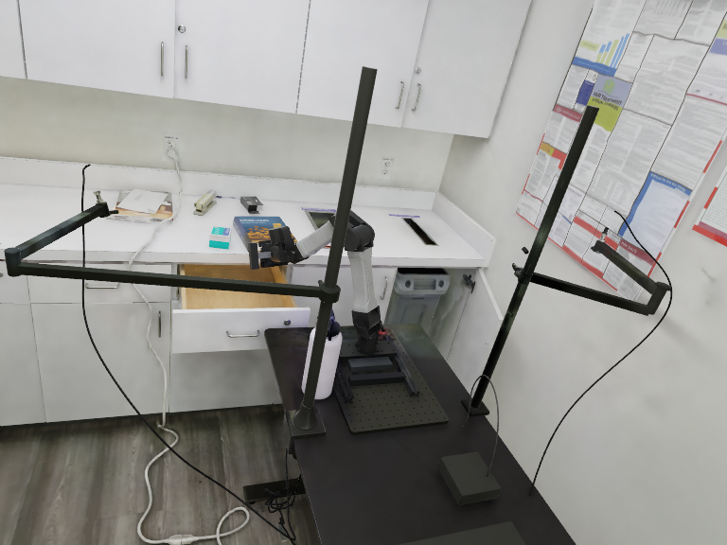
The z-distance from the camera to the magazine at pixel (165, 209) is 2.04 metres.
In terms of distance to the camera, between the cabinet door at pixel (446, 63) and the cord at pixel (174, 539) the larger belongs to the cabinet door.
Of the spot at (387, 264) and the spot at (632, 325), the shallower in depth is the spot at (632, 325).
The distance between the camera and the spot at (188, 505) comes out to 1.89 metres.
The camera sees the spot at (111, 491) at a depth of 1.88 metres.
